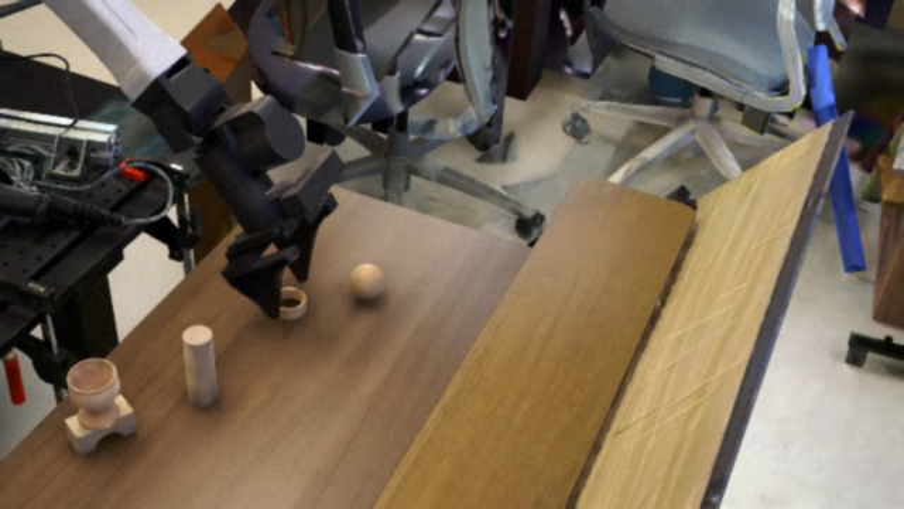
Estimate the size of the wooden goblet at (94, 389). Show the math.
Physical size: about 7.1 cm
Edge pixels: (87, 359), (103, 429)
Size in the image = sqrt((103 - 87)^2 + (429 - 359)^2) = 72 px
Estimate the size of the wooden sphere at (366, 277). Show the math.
Physical size: about 4.1 cm
Edge pixels: (366, 264), (366, 299)
Size in the image = 299 - 264 = 35 px
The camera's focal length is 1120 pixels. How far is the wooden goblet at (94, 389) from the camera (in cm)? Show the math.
Depth = focal length * physical size / size in the image = 1120 * 7.1 / 72 = 110.4 cm
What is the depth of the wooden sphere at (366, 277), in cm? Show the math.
Depth = focal length * physical size / size in the image = 1120 * 4.1 / 35 = 131.2 cm
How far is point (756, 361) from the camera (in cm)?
92.0
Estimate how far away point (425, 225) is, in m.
1.447
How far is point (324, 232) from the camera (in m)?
1.421
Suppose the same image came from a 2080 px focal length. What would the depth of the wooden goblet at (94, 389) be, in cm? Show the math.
Depth = focal length * physical size / size in the image = 2080 * 7.1 / 72 = 205.1 cm
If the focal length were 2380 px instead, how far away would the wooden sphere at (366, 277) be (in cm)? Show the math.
Depth = focal length * physical size / size in the image = 2380 * 4.1 / 35 = 278.8 cm
